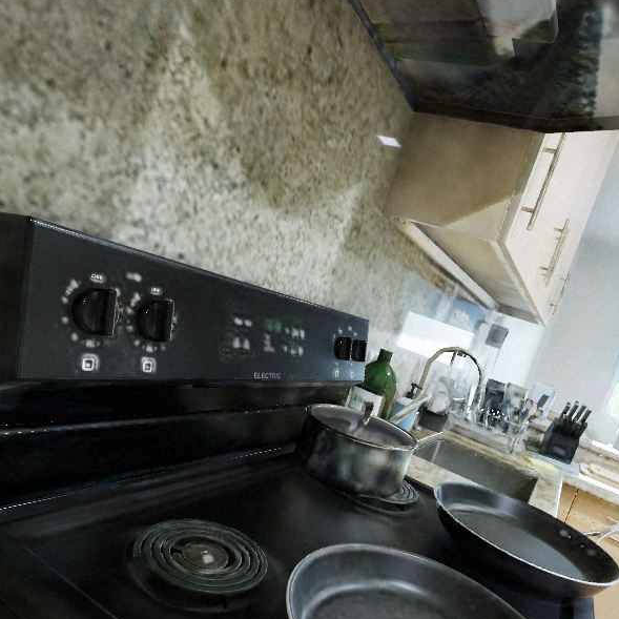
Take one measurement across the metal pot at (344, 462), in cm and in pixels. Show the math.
True span ≈ 19.6 cm
Edge pixels: (298, 439), (403, 476)
Apparent span = sqrt((403 - 298)^2 + (476 - 439)^2) = 111 px
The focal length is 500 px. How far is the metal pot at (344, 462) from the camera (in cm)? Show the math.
Distance = focal length * true span / apparent span = 500 * 19.6 / 111 = 88.3 cm
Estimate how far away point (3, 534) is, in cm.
46.6
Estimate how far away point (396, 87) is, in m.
1.020
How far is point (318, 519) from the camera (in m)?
0.741
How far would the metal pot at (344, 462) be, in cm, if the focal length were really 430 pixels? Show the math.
Distance = focal length * true span / apparent span = 430 * 19.6 / 111 = 75.9 cm
